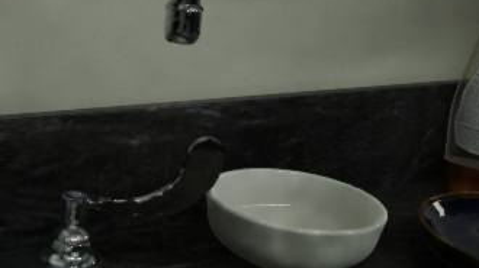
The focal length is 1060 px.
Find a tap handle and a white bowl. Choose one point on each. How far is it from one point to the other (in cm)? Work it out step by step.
Tap handle: pixel (202, 170), depth ≈ 71.8 cm
White bowl: pixel (263, 232), depth ≈ 74.3 cm
Offset in the image plane ≈ 6.1 cm
Depth offset = 74.3 - 71.8 = 2.5 cm
Distance = √(offset in the image plane² + depth offset²) = √(6.1² + 2.5²) = 6.6 cm
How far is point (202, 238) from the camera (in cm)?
84.1
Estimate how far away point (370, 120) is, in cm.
97.5
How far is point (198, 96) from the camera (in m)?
0.841
